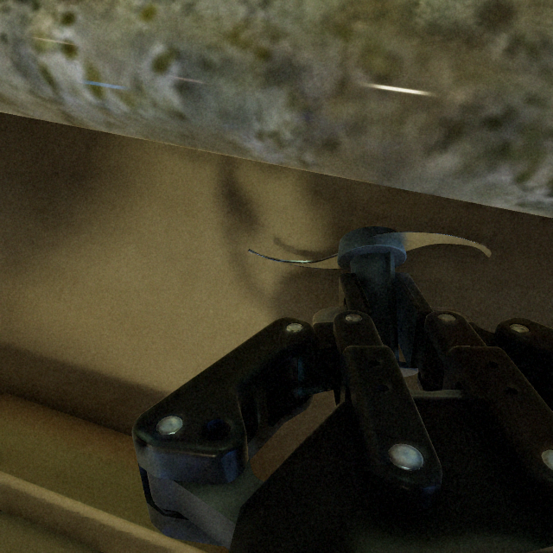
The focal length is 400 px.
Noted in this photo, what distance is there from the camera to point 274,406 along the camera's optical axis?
11.9cm

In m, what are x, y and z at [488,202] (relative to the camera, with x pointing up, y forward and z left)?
(0.016, 0.086, -0.046)

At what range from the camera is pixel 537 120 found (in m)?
0.07

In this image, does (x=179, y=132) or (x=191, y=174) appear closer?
(x=179, y=132)

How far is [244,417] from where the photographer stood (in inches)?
4.21

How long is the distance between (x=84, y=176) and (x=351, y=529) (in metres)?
0.23

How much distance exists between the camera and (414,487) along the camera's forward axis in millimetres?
63

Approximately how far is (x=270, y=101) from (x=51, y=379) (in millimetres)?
206

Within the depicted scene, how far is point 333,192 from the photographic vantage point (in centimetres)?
20.9

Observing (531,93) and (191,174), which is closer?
(531,93)

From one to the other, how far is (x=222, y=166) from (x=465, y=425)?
0.18m

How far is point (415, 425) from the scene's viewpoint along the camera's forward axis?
74mm

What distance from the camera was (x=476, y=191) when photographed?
0.268ft

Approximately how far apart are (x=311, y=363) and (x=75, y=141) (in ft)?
0.69

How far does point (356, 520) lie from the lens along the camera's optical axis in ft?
0.21

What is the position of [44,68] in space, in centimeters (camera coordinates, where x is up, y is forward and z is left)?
(4.5, 8.6, 5.0)

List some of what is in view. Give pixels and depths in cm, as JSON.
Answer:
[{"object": "food processor blade", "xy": [377, 259], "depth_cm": 16.0}]

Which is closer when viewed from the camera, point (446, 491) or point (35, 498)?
point (446, 491)
